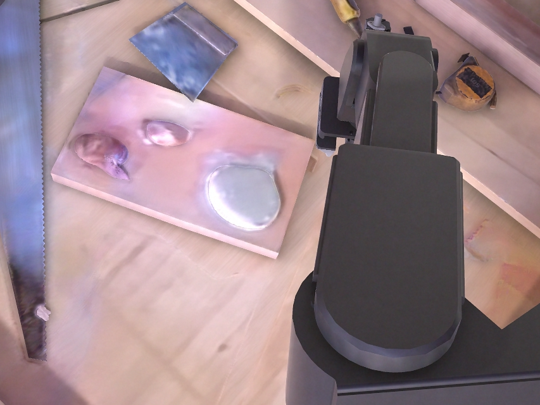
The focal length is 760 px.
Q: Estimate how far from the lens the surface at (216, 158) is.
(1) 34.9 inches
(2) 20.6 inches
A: (1)
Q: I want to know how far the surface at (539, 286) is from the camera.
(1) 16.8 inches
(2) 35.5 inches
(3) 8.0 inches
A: (2)
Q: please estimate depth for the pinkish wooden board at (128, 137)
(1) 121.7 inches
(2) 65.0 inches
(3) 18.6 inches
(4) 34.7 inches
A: (4)
